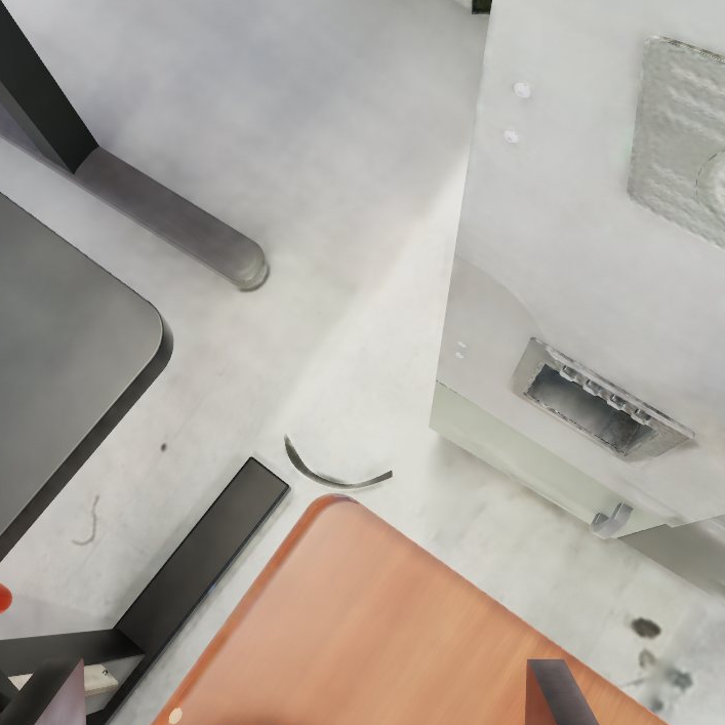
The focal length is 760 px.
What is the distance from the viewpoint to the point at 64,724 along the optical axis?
13.8cm

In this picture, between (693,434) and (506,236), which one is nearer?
(506,236)

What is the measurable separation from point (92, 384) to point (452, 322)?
32.4cm

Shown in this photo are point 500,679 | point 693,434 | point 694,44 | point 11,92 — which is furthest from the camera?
point 11,92

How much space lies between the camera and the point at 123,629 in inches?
37.07

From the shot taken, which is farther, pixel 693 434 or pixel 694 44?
pixel 693 434

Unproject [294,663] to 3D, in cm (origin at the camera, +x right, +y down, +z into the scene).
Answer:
(-2.3, 10.4, 26.4)

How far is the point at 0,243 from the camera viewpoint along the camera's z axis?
334mm

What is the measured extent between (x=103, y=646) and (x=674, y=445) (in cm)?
64.4

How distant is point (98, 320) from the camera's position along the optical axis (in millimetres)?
320

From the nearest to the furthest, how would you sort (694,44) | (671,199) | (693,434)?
(694,44)
(671,199)
(693,434)

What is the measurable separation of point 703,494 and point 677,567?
328mm

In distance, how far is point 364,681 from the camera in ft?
0.857

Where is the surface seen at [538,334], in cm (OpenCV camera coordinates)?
(11.6, -1.8, 50.1)

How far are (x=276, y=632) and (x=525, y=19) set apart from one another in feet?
0.764

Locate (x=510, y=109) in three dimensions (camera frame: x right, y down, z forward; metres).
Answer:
(0.062, -0.106, 0.319)

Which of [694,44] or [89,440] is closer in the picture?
[694,44]

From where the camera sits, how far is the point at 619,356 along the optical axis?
1.497ft

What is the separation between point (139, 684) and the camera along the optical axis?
0.944m

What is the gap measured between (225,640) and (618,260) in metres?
0.247

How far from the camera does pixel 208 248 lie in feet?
3.597

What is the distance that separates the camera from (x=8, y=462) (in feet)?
0.995

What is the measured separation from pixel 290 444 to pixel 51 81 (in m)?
0.577
